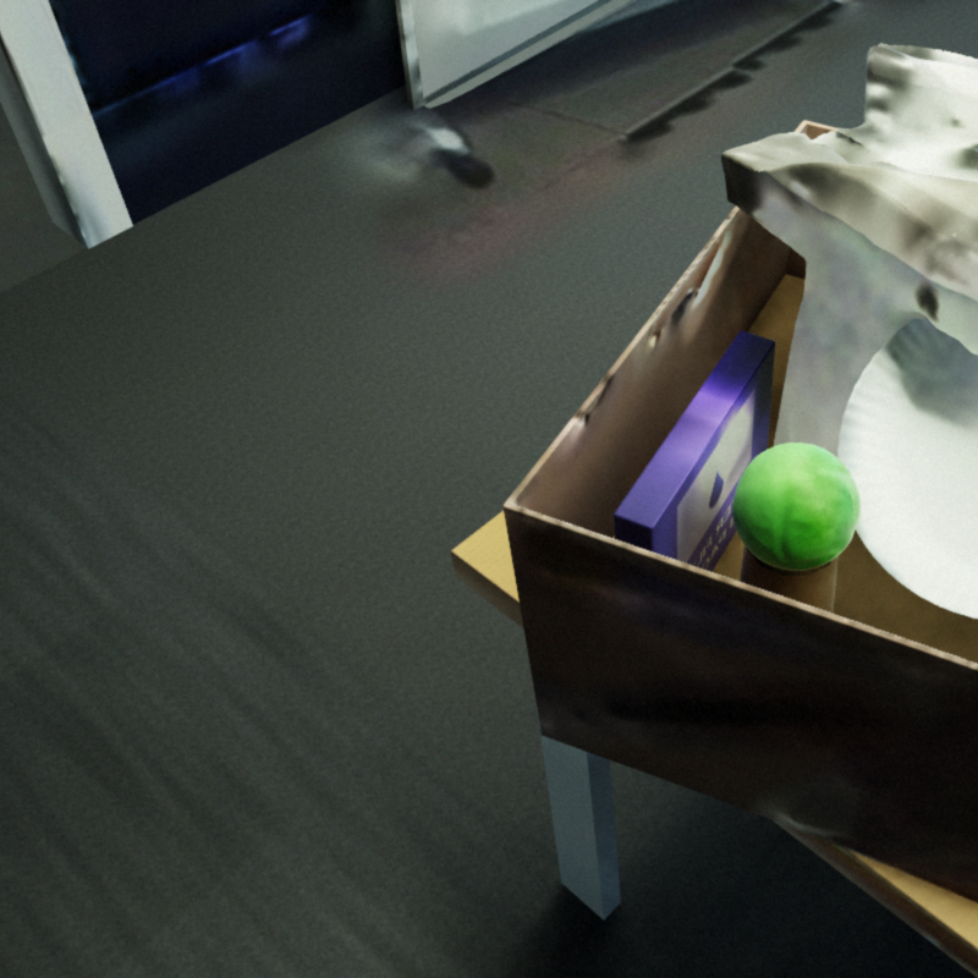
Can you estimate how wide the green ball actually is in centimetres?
~7.7 centimetres
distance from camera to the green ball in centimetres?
~75.5 centimetres
